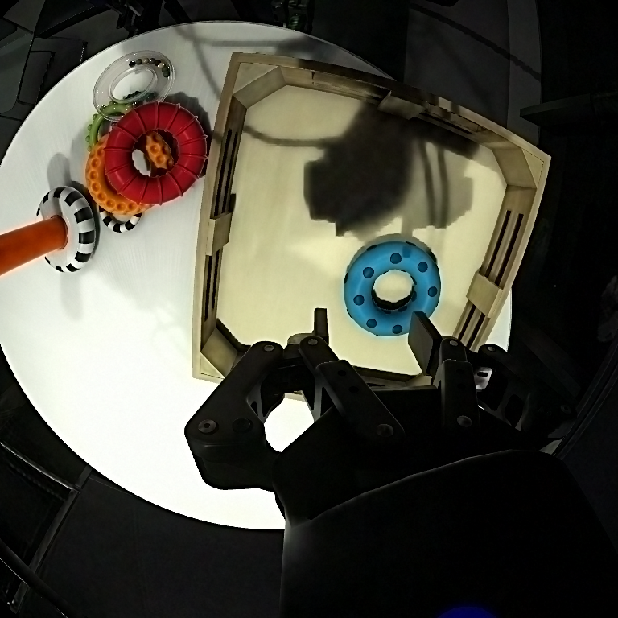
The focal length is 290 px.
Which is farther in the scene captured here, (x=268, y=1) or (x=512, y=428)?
(x=268, y=1)

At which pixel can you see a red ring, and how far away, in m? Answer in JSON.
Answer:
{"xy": [118, 145], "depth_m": 0.171}

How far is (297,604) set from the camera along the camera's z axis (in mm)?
32

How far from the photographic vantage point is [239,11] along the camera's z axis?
0.346 meters

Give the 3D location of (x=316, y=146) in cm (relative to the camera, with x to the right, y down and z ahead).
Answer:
(0.7, -14.4, 23.0)

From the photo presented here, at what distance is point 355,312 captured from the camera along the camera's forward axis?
27.0 centimetres

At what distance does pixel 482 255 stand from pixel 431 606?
31.2cm

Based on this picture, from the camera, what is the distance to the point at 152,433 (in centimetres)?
40.9

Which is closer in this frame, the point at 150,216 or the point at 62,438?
the point at 150,216

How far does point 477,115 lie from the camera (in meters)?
0.167

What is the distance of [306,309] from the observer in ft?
0.981

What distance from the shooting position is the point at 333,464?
70 mm

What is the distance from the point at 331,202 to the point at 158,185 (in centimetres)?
15.4

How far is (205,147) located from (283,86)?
0.089 metres

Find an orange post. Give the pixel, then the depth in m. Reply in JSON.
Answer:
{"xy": [74, 231], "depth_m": 0.240}

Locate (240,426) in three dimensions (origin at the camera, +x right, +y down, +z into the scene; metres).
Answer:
(-0.019, 0.033, 0.076)

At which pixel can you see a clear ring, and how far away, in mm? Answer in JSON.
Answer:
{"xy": [154, 92], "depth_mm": 180}

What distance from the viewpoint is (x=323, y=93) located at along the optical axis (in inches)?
8.21

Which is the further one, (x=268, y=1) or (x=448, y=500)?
(x=268, y=1)

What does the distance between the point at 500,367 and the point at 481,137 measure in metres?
0.211
